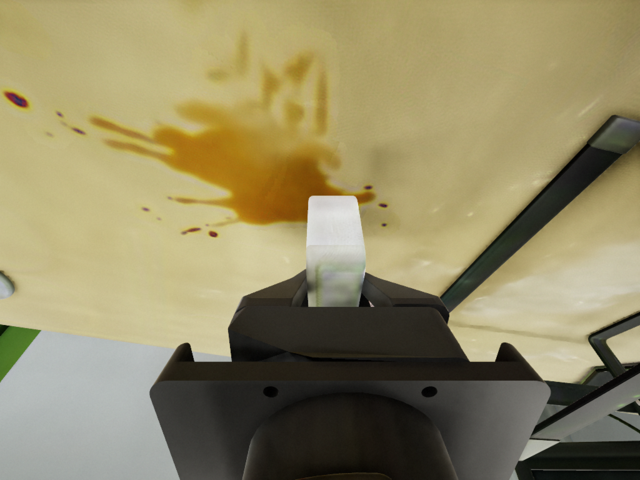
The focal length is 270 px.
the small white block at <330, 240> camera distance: 5.1 inches
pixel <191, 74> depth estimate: 5.7 inches
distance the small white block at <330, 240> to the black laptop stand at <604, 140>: 7.0 inches
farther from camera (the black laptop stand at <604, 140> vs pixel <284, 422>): The black laptop stand at <604, 140>
